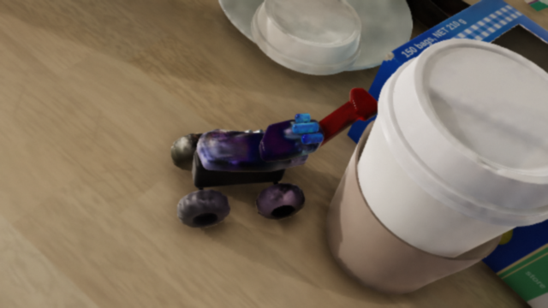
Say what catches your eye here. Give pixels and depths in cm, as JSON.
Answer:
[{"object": "toy truck", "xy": [235, 148], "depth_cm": 25.0}]

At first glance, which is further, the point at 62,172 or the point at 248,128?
the point at 248,128

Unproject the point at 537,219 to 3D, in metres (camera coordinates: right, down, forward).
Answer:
(0.102, 0.025, 0.178)

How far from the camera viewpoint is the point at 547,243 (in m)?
0.25

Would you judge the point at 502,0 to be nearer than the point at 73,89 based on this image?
No

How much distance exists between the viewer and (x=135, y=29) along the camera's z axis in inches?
13.82

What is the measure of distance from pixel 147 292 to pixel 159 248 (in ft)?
0.08

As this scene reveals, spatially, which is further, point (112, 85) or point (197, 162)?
point (112, 85)

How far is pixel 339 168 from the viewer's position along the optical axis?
31.5cm

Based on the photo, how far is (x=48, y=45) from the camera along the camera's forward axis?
32.4cm

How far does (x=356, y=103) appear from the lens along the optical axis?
260mm

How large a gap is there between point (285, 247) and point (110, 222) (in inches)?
4.00

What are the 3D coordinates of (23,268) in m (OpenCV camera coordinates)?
(-0.129, 0.059, 0.237)

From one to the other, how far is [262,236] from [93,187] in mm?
103

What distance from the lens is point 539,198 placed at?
0.17m

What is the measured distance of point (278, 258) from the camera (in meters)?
0.27

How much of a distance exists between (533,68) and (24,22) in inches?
12.84

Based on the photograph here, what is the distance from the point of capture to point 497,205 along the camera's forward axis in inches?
6.71
